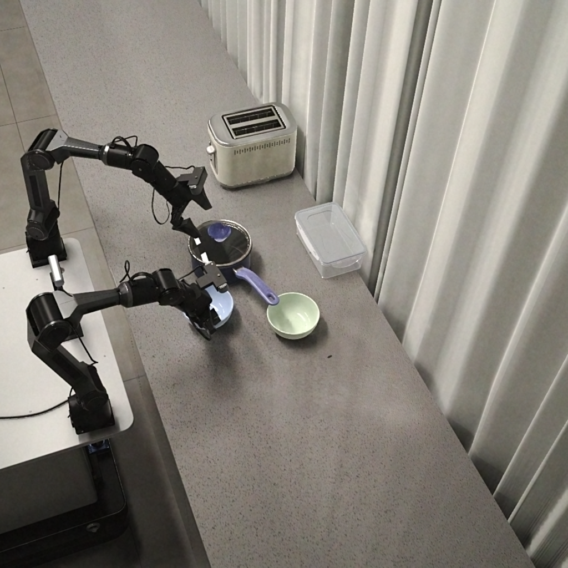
Query: So which is further, the spot at pixel (145, 416) or the green bowl near (298, 312)? Reply in plain English.
Result: As for the spot at pixel (145, 416) and the green bowl near (298, 312), the farther away is the spot at pixel (145, 416).
Query: Say the depth of the spot at pixel (164, 16). Reply in plain English.
Result: The spot at pixel (164, 16) sits 9.7 feet from the camera.
Query: Please report the distance between the lens and the dark blue saucepan near (260, 287). Reply in plain English.
Result: The distance between the lens and the dark blue saucepan near (260, 287) is 6.6 feet.
Query: Depth of the spot at pixel (342, 436) from the viewer? Reply in plain English.
Result: Along the camera's viewing axis, the spot at pixel (342, 436) is 6.1 feet out.
Query: The spot at pixel (414, 42) and the spot at pixel (159, 425): which is further from the camera? Reply in plain English.
Result: Checking the spot at pixel (414, 42) against the spot at pixel (159, 425), the farther from the camera turns out to be the spot at pixel (159, 425).
Query: Report the depth value at the spot at pixel (552, 375). Reply in plain English.
Result: The range from the camera to the spot at pixel (552, 375) is 5.1 feet.
Query: How far is the spot at pixel (159, 425) from the spot at pixel (145, 416)? Reply in plain English.
Result: Measured in 3D, the distance from the spot at pixel (159, 425) to the spot at pixel (145, 416) is 1.7 feet.
